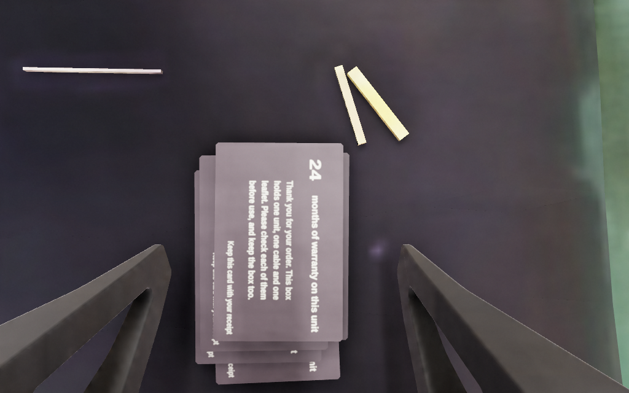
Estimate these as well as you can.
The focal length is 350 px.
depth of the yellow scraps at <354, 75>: 16 cm
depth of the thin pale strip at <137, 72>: 16 cm
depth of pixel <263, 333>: 14 cm
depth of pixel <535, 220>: 16 cm
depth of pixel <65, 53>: 16 cm
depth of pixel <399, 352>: 16 cm
